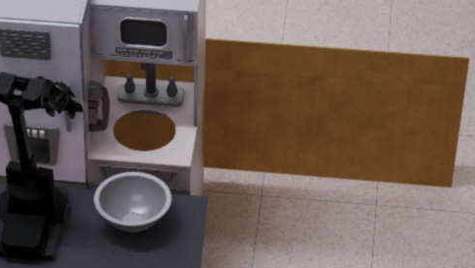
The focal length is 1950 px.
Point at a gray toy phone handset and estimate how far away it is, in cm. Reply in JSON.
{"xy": [99, 90], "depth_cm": 457.5}
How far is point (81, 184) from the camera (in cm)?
473.6
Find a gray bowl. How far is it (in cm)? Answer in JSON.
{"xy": [137, 211], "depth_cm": 433.1}
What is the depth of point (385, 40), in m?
5.65
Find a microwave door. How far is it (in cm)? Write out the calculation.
Pixel: (175, 28)
Edge pixels: (92, 31), (193, 38)
Size in pixels = sqrt((193 - 92)^2 + (38 - 31)^2) = 101 px
Real size: about 23.9 cm
Depth = focal length * real size / size in pixels = 1950 * 23.9 / 101 = 461.4 cm
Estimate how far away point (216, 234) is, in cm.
512.2
